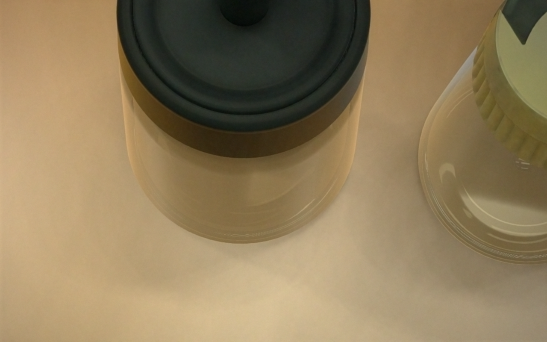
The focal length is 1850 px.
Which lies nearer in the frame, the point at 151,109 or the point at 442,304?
the point at 151,109

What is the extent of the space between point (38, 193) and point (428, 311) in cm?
12.0

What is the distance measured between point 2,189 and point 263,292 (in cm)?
8.3

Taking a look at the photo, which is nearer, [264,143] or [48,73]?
[264,143]

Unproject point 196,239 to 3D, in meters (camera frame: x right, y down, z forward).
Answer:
(-0.023, 0.020, 0.544)

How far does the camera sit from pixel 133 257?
21.33 inches

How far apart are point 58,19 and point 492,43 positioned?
0.539ft

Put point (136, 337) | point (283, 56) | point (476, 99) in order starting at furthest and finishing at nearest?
point (136, 337), point (476, 99), point (283, 56)

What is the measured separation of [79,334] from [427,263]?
4.09 inches

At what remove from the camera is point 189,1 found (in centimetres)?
44.5

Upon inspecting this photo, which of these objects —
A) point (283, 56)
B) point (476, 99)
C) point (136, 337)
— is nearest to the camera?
point (283, 56)

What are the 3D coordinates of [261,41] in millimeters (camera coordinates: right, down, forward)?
(-3, -31, 442)

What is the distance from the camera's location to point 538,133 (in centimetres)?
45.1

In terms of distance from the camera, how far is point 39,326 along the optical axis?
536 mm

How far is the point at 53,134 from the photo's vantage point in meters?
0.552

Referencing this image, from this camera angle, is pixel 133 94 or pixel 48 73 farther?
pixel 48 73

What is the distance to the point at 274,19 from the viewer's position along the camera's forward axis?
443 millimetres

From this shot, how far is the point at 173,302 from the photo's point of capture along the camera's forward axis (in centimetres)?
53.9

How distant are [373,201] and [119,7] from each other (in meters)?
0.131

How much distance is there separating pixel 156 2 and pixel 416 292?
14.0cm

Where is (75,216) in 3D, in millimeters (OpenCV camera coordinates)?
(-58, 13, 545)

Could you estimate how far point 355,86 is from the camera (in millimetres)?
458

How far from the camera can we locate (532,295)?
0.541 meters
